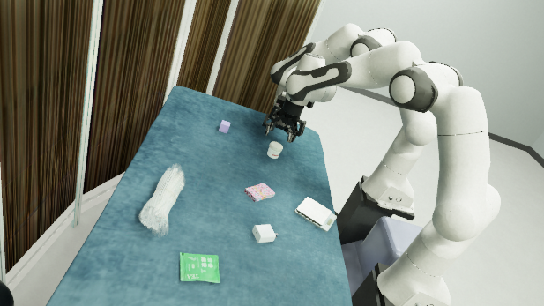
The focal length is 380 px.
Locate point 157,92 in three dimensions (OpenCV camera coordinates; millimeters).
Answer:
(-562, -298, 1874)

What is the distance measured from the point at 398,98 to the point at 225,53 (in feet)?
4.924

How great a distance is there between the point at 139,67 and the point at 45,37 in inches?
23.21

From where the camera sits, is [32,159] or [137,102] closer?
[32,159]

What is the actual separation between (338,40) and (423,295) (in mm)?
901

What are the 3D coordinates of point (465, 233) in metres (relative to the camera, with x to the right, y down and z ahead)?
(0.430, 0.179, 0.863)

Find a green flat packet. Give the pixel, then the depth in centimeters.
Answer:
[195, 269], 95.3 centimeters

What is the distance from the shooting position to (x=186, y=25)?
1768 mm

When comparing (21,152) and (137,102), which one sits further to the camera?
(137,102)

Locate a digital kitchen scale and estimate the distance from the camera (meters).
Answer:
(312, 211), 1.303 meters

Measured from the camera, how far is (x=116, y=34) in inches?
57.11

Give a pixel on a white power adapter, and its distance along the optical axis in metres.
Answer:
[264,236], 1.105 metres

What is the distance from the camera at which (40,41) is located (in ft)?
3.495

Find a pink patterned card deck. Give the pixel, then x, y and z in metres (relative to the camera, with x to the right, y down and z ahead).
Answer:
(255,192), at (-0.056, 0.133, 1.281)

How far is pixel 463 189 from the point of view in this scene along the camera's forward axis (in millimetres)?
892

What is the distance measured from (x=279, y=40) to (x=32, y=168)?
4.976ft

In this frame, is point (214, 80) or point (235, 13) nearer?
point (235, 13)

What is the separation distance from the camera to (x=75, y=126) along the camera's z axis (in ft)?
4.797

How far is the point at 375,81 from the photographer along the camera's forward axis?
3.542 feet

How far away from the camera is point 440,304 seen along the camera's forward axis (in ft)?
3.489

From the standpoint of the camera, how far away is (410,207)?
1540 millimetres
